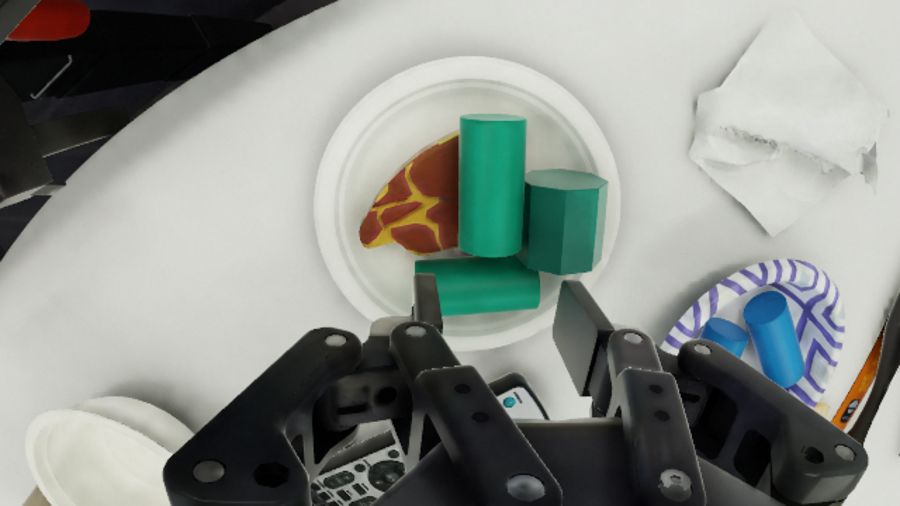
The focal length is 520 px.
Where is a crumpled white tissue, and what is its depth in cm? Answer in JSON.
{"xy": [827, 117], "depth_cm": 20.4}
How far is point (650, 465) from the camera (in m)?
0.07
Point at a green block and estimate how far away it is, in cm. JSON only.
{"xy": [570, 210], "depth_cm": 21.7}
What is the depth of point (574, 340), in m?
0.15
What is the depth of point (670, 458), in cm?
7.4
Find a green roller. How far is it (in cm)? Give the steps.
Location: (485, 225)
Opposite edges: (489, 257), (494, 113)
Size in the image = √((494 - 489)² + (257 - 113)²) = 144 px
Physical size ≈ 6.2 cm
Depth = focal length · physical size / size in the image = 520 · 6.2 / 144 = 22.4 cm
